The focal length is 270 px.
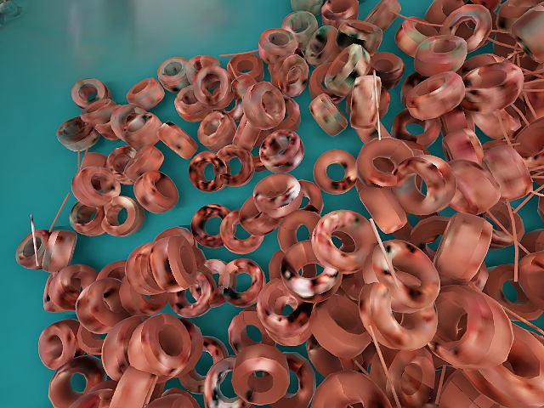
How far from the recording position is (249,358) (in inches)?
4.84

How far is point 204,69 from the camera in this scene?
176 mm

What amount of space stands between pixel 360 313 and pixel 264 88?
0.12 meters

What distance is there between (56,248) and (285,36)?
0.653ft

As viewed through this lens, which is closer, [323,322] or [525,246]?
[323,322]

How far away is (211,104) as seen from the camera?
0.18 meters

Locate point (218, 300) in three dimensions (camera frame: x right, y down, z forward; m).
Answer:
(-0.029, 0.053, 0.151)

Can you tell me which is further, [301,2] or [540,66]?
[301,2]

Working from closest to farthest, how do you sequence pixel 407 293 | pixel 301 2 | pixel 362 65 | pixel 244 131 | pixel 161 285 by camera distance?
pixel 407 293 → pixel 161 285 → pixel 362 65 → pixel 244 131 → pixel 301 2

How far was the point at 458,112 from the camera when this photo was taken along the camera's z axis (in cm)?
14.8

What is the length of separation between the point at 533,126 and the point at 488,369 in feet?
0.41

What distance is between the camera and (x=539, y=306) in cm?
12.0

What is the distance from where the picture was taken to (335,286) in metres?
0.11

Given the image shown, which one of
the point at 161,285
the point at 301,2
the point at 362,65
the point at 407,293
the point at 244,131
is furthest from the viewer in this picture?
the point at 301,2

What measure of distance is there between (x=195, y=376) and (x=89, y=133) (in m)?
0.18

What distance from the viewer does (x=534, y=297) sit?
121mm

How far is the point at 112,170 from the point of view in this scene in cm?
18.6

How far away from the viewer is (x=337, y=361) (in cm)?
13.6

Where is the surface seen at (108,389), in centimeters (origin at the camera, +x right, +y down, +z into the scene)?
(-6.8, 7.7, 11.3)

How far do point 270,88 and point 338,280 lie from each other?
0.369ft

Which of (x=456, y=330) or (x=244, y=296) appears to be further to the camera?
(x=244, y=296)

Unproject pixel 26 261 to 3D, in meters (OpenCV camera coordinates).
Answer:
(-0.157, 0.037, 0.176)

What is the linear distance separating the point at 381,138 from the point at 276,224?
0.07m
